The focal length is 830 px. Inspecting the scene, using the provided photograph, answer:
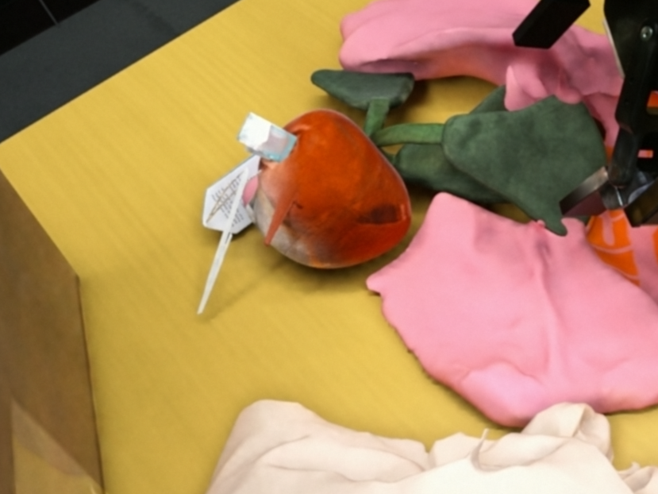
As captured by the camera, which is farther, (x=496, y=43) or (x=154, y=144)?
(x=154, y=144)

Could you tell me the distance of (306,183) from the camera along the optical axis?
393 millimetres

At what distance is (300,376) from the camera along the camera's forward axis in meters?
0.409

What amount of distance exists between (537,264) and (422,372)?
0.076 m

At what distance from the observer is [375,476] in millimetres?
336

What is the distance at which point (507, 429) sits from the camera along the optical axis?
0.369 metres

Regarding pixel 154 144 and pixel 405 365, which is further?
pixel 154 144

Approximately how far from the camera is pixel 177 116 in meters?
0.549

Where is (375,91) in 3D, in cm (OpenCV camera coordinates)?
(2.7, -8.9, 47.4)

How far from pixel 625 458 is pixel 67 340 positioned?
0.265m

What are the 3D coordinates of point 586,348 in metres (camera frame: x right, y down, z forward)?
(0.117, 0.046, 0.373)

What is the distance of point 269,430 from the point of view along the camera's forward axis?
369 millimetres

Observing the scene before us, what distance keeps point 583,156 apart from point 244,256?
0.190 metres

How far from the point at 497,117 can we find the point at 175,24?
164.0 centimetres

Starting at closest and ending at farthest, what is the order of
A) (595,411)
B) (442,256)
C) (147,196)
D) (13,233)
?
1. (595,411)
2. (13,233)
3. (442,256)
4. (147,196)

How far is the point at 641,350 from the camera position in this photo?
0.359 meters

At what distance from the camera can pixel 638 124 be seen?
12.43 inches

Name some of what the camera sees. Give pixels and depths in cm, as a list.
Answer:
- red-orange plush (345, 175): 39.1 cm
